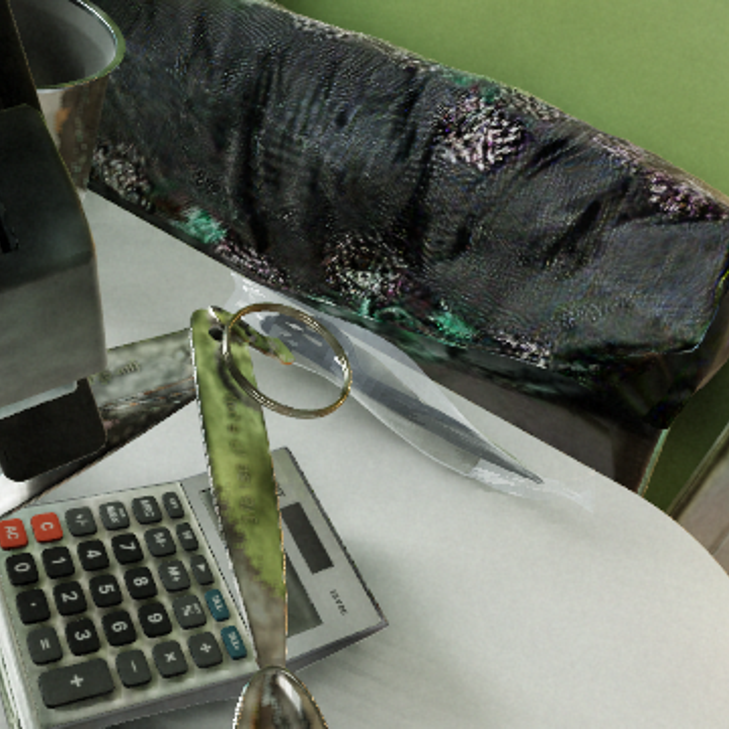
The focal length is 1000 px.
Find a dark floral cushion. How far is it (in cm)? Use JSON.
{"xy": [456, 169], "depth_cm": 94.6}
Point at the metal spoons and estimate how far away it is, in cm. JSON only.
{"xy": [219, 355], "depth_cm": 21.2}
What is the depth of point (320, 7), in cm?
113.4
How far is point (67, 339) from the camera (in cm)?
13.8
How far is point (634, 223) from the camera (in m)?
0.879
